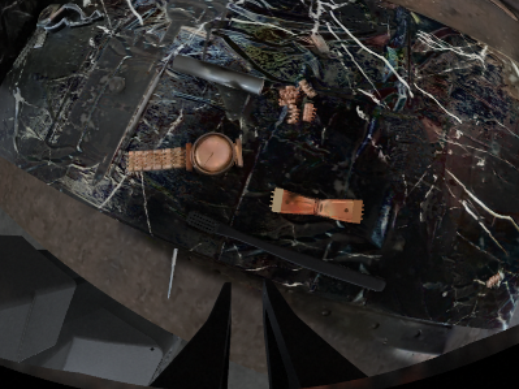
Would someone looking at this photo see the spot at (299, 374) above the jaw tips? no
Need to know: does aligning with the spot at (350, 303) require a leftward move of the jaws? no
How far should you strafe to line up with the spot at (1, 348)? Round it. left 31 centimetres
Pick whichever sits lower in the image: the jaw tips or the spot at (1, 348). the spot at (1, 348)
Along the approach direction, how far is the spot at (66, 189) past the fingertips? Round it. 14 centimetres
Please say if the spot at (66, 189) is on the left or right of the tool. left
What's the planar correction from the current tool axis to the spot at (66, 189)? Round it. left 18 centimetres / down 3 centimetres
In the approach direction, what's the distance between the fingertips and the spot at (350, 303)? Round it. 6 centimetres
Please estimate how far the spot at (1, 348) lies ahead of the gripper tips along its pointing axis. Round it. 2 centimetres
